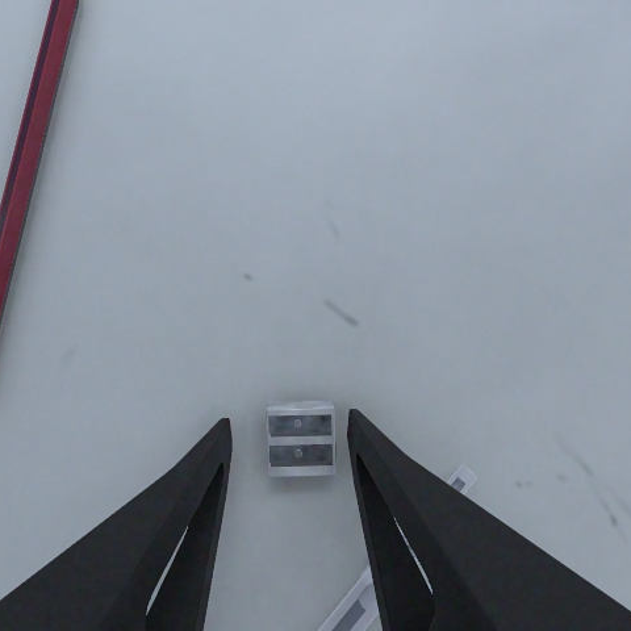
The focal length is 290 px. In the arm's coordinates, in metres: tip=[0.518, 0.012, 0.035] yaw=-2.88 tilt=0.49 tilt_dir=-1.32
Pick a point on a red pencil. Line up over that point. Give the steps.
Red pencil: pixel (57, 41)
Spot straight below the gripper: (289, 419)
Error right in the picture ≈ -0.094 m
Error up in the picture ≈ 0.159 m
Picture right, in the arm's axes = (cos(yaw), sin(yaw)) = (cos(-2.88), sin(-2.88)) = (-0.966, -0.259)
Picture up, in the arm's axes = (-sin(yaw), cos(yaw)) = (0.259, -0.966)
Move = error right * picture right + error up * picture up = -0.094 * (-0.966, -0.259) + 0.159 * (0.259, -0.966) = (0.132, -0.129) m
Target = tip + move = (0.518, 0.012) + (0.132, -0.129) = (0.650, -0.117) m
Length of the move = sqrt(0.132^2 + (-0.129)^2) = 0.185 m
Already lined up (within 0.02 m)? 0.185 >= 0.02, so no
